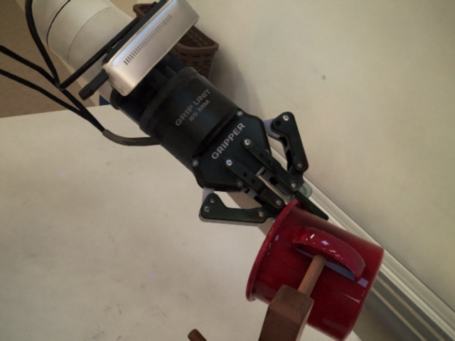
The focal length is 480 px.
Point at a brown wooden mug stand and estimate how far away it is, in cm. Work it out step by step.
Location: (293, 302)
Edge pixels: (276, 293), (311, 306)
Span in pixels = sqrt((311 - 276)^2 + (306 - 293)^2) = 37 px
True span ≈ 2.3 cm
Depth = focal length * true span / span in pixels = 480 * 2.3 / 37 = 29.8 cm
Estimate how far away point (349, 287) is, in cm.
36.8
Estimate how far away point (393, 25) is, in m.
0.795
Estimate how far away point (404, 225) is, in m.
0.857
